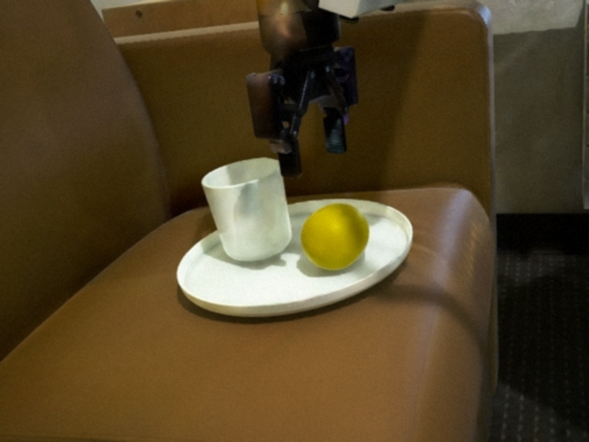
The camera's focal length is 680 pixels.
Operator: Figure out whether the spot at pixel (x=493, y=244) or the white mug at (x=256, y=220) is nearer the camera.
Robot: white mug at (x=256, y=220)
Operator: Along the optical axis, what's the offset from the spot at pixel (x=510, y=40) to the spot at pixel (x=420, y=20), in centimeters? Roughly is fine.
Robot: -61
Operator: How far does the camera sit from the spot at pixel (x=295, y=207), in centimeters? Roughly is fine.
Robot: 89
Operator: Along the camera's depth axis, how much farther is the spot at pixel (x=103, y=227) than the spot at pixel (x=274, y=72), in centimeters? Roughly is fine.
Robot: 35
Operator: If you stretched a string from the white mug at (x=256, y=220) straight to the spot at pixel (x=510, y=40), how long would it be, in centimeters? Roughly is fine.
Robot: 103
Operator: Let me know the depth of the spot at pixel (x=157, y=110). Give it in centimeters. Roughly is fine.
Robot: 111
